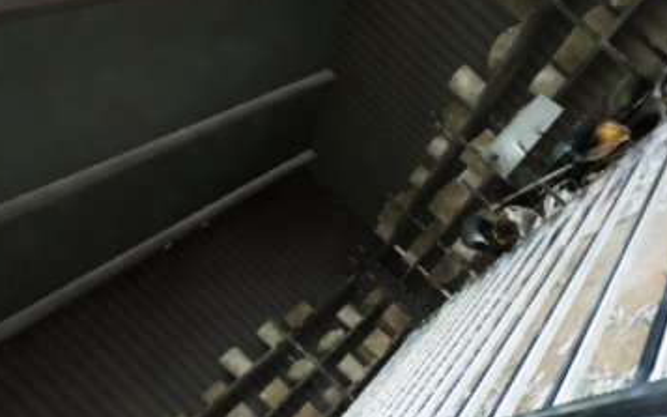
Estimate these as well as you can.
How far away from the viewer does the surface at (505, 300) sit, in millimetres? About 1013 mm from the camera.
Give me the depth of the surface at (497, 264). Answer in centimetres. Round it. 160 cm or so.
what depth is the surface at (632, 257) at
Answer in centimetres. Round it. The depth is 51 cm.
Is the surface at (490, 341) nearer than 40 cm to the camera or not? No
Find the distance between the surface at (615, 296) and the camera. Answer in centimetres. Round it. Close to 46 cm.
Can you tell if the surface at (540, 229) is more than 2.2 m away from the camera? No
